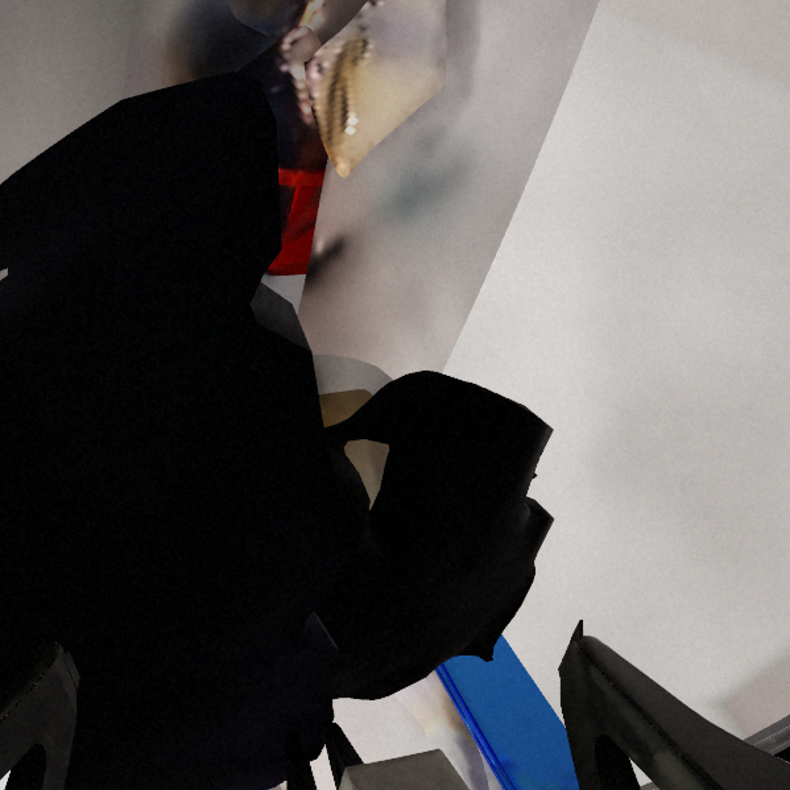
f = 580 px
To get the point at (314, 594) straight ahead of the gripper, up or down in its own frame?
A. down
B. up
A. down
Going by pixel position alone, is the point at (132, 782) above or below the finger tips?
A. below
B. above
A. below
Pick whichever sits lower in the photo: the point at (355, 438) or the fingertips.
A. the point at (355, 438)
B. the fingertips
B. the fingertips
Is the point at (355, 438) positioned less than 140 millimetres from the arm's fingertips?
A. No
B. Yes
A. No
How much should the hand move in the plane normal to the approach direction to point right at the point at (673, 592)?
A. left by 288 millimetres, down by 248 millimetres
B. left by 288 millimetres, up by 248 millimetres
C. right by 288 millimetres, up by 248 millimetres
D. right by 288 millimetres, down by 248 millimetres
D. right by 288 millimetres, down by 248 millimetres
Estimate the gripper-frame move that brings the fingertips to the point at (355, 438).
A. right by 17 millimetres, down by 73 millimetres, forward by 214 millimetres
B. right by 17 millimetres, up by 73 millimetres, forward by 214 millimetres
A. right by 17 millimetres, down by 73 millimetres, forward by 214 millimetres
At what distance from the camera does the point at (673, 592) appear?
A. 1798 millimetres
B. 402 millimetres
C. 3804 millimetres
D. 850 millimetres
B. 402 millimetres
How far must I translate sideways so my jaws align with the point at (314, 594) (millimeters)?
Left by 2 millimetres.
